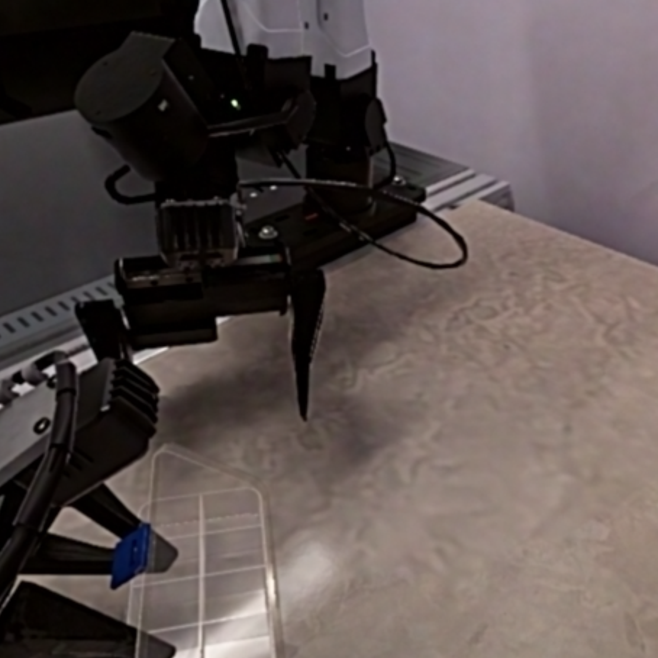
Let me know the depth of the clear plastic pill container near 181,560.
[A] 5 cm
[B] 30 cm
[C] 16 cm
[D] 9 cm
=> B
In this picture, how far from the camera is the spot at pixel 28,467?
[A] 45 cm
[B] 24 cm
=> B
How far back from the lens is the spot at pixel 145,548?
[A] 16 cm
[B] 30 cm
[C] 55 cm
[D] 9 cm
=> B
The spot at pixel 571,158 — depth?
[A] 35 cm
[B] 297 cm
[C] 145 cm
[D] 71 cm
=> D
So how far away from us is the spot at pixel 532,268 in this picture?
[A] 62 cm
[B] 134 cm
[C] 291 cm
=> A
Give the 3D distance separating the spot at pixel 571,158 and the clear plastic pill container near 181,560.
[A] 34 cm
[B] 60 cm
[C] 19 cm
=> B
